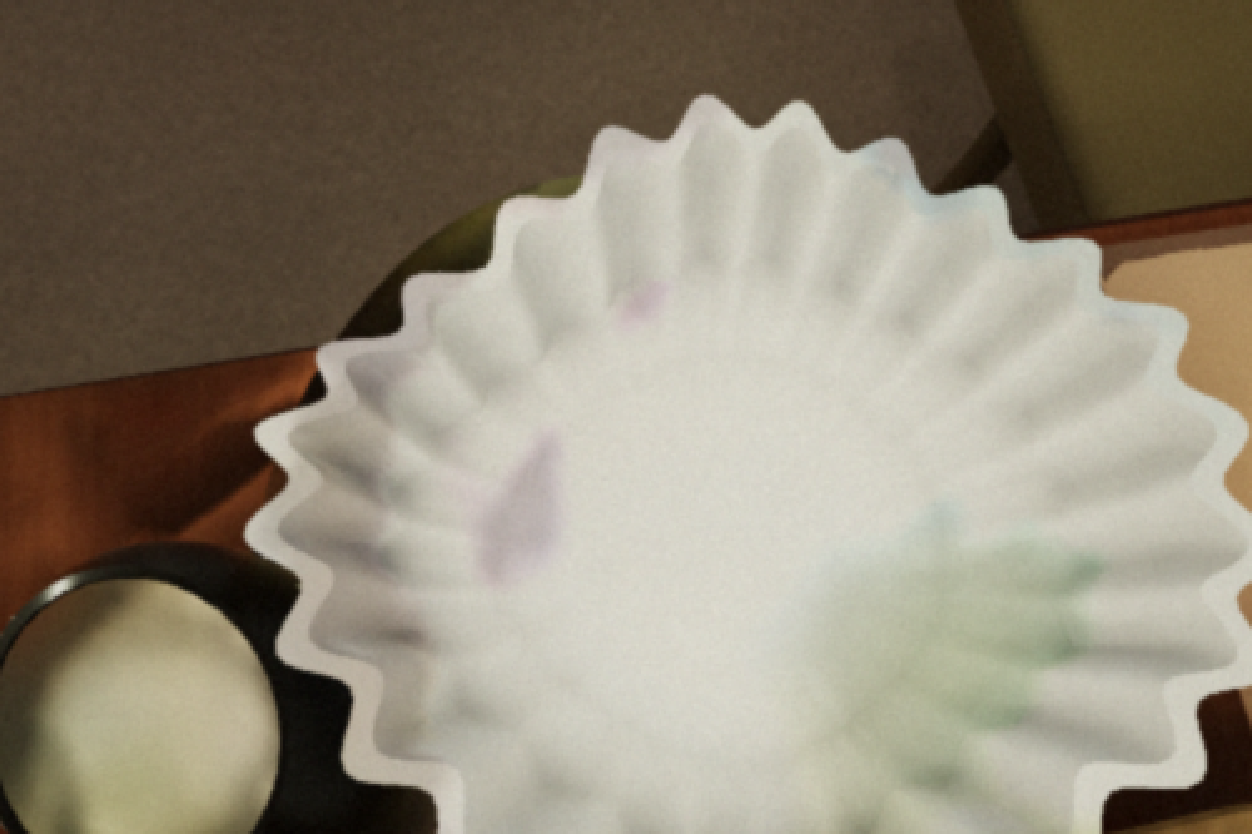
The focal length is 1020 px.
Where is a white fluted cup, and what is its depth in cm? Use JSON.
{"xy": [805, 652], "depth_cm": 17.8}
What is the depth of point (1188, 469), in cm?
14.8
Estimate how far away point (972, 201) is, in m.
0.17
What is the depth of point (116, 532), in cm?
21.5
